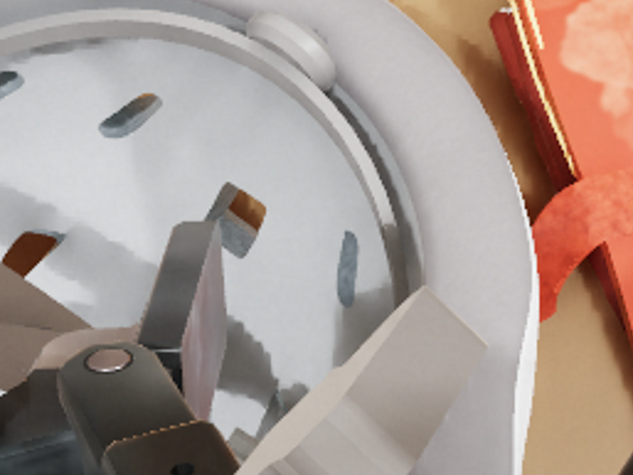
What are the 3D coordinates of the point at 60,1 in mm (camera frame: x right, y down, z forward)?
(-59, -55, 336)

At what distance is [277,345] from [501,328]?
98 mm

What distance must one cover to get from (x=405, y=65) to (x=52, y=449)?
0.570 ft

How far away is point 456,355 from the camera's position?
0.111 metres

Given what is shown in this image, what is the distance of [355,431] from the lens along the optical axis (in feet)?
0.331

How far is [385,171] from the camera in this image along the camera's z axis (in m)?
0.331

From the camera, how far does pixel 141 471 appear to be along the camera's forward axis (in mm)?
143

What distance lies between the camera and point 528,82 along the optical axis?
1.424 ft

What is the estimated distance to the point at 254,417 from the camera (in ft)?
1.231

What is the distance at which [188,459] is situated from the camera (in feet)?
0.474

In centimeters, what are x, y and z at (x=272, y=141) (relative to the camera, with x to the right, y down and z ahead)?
(-1.1, -2.4, 36.3)

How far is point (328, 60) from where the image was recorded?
321 mm

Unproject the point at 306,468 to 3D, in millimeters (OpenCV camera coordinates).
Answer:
(-1, 16, 102)

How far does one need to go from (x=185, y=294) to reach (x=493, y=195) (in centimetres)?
13.0

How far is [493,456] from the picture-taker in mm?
285
